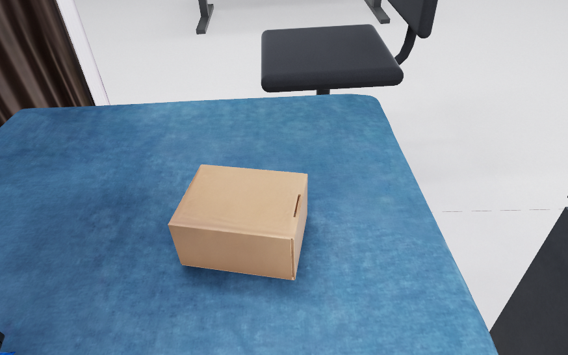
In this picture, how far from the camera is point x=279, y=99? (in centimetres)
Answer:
62.6 centimetres.
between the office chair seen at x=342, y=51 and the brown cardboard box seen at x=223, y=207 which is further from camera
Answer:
The office chair.
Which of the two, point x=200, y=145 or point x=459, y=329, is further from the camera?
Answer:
Point x=200, y=145.
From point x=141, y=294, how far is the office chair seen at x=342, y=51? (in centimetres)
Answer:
117.3 centimetres.
